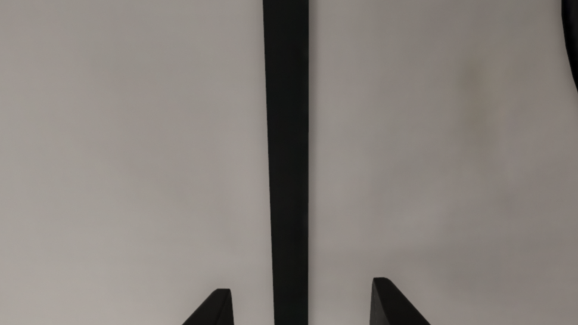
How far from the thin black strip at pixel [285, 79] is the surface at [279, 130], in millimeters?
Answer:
10 mm
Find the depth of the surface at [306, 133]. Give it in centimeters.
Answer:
11.0 cm
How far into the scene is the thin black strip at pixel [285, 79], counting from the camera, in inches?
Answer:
4.1 in
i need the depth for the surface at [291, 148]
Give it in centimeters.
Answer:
11.2 cm
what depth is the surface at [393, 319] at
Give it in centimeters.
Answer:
8.8 cm
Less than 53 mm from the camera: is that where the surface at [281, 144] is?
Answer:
nope
